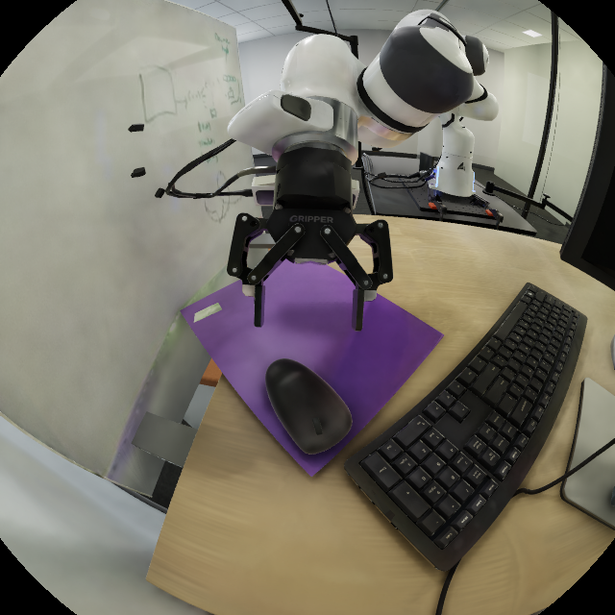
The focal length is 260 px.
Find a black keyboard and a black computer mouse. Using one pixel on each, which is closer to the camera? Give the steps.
Black keyboard: at (437, 474), depth ≈ 18.1 cm
Black computer mouse: at (305, 393), depth ≈ 23.6 cm
Compare the depths: 18.1 < 23.6
Answer: black keyboard
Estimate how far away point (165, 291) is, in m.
0.334
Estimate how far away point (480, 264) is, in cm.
43.2
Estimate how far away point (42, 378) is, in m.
0.148
